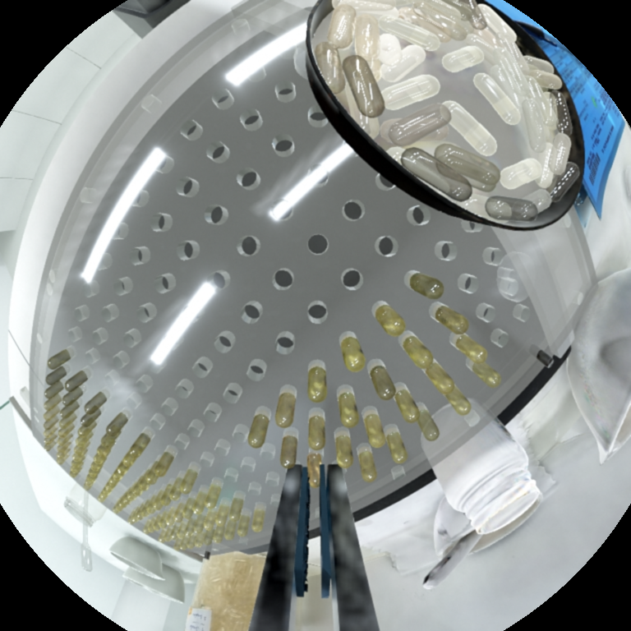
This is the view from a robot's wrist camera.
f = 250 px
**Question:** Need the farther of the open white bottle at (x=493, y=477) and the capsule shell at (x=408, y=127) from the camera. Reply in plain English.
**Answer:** The open white bottle is deeper.

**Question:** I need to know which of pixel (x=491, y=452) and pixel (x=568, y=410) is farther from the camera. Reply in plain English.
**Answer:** Pixel (x=568, y=410), I'd say.

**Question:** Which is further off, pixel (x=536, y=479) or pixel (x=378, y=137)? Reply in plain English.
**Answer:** Farther: pixel (x=536, y=479)

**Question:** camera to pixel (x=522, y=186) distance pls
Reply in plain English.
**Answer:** 6.2 cm from the camera.

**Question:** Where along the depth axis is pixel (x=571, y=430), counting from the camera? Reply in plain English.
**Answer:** Close to 18.0 cm.

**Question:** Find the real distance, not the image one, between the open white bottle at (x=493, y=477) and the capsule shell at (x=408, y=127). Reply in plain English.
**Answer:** ~14.0 cm

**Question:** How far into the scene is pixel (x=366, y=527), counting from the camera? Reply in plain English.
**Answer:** About 20.7 cm from the camera.

